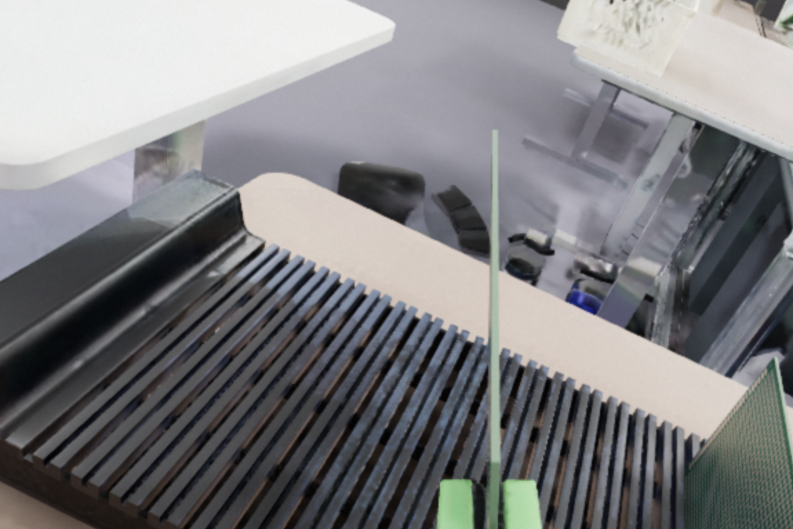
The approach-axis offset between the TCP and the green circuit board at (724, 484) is 13 centimeters.
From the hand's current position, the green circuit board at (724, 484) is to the right.
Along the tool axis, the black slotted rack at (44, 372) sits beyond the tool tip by 10 centimeters.
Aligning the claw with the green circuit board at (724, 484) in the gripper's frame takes 11 centimeters to the right and 8 centimeters down.
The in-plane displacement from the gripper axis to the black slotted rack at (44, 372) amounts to 17 centimeters to the left and 2 centimeters down.
